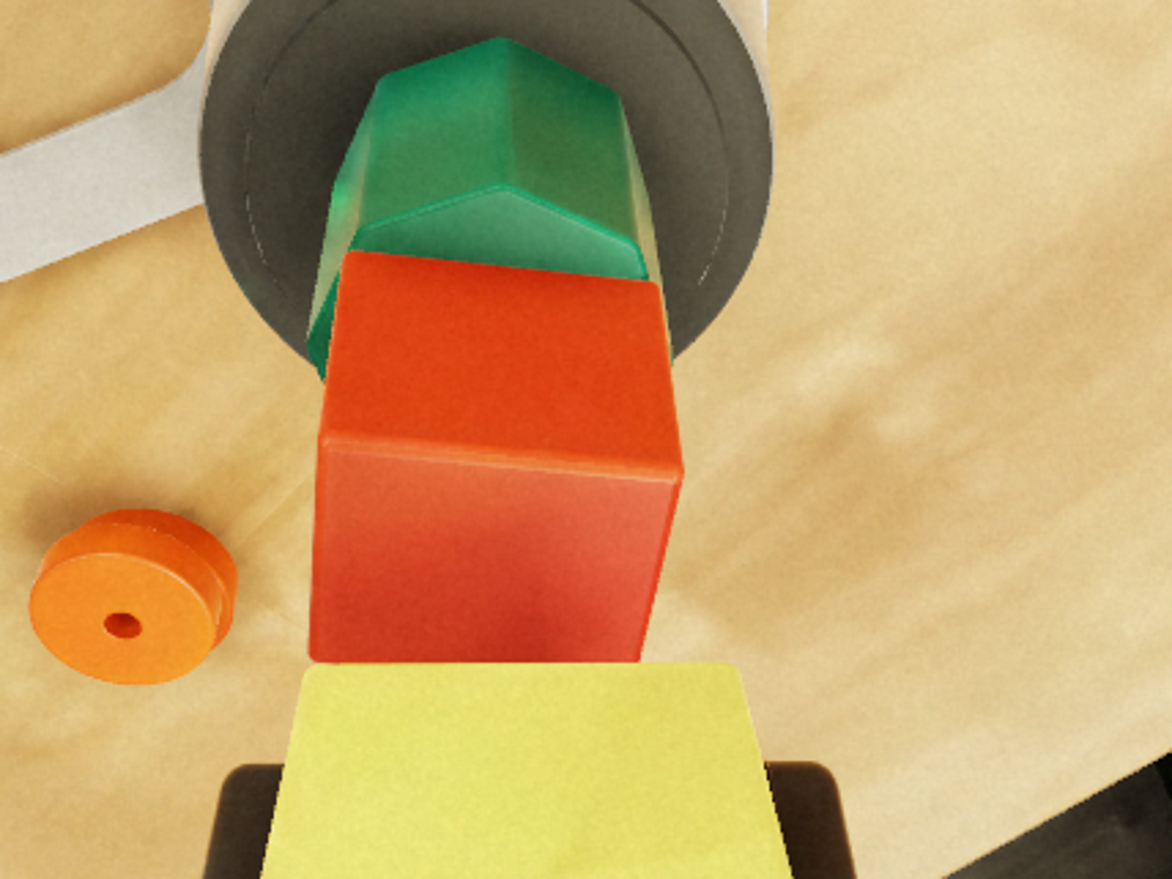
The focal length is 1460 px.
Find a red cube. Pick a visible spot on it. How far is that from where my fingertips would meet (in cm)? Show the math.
Where the fingertips would meet: at (528, 836), depth ≈ 11.5 cm
Red cube: at (538, 472), depth ≈ 12.8 cm
Ahead = object depth − fingertip depth = 12.8 − 11.5 = 1.3 cm
Right of the fingertips ≈ 0.1 cm
Down from the fingertips ≈ -3.0 cm
Straight-line distance = √(ahead² + right² + down²) = √(1.3² + 0.1² + (-3.0)²) = 3.3 cm
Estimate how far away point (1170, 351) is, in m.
0.27
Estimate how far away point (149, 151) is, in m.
0.24
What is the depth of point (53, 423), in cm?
28.1
